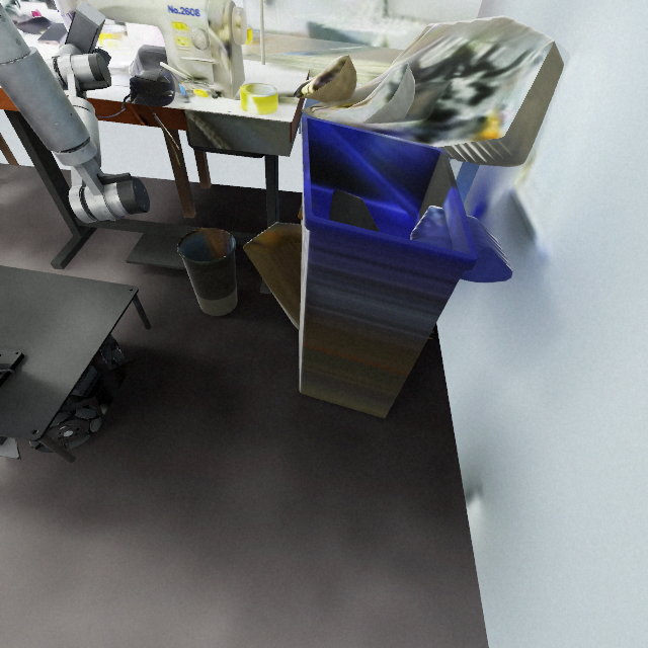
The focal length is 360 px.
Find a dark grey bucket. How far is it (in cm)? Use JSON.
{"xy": [200, 251], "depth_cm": 143.3}
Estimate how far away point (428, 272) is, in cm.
75.2
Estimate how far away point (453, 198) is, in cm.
83.5
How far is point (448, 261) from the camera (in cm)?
70.4
